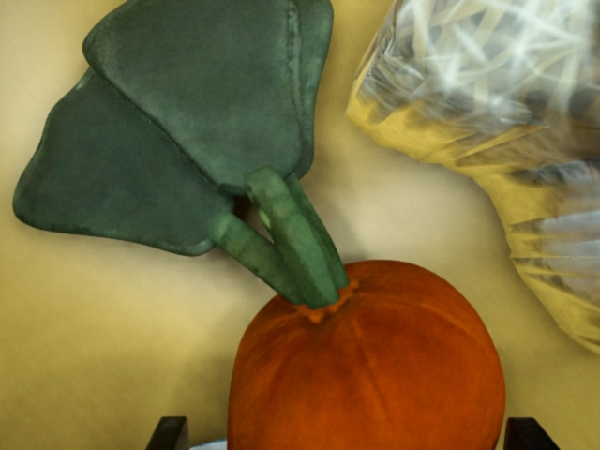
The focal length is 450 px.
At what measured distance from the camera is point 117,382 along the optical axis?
167mm

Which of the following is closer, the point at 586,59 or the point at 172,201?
the point at 586,59

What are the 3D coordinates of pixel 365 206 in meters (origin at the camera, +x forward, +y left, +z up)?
(0.171, -0.025, 0.007)

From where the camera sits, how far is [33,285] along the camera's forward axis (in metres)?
0.164

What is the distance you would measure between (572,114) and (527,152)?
1.15 inches

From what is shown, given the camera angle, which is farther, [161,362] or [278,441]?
[161,362]

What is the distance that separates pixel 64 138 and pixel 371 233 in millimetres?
114

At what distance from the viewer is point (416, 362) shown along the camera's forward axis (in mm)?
106

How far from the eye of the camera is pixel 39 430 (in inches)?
6.51

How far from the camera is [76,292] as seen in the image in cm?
16.5

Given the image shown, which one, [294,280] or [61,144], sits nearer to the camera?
[294,280]

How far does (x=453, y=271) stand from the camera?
174 mm

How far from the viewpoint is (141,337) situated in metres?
0.167

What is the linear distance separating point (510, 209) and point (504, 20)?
3.51 inches

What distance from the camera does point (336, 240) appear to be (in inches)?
6.72

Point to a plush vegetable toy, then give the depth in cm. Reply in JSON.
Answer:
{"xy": [226, 98], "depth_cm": 13.5}

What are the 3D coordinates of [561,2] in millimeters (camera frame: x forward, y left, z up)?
(90, -52, 44)

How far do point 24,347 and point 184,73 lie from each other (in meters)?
0.114
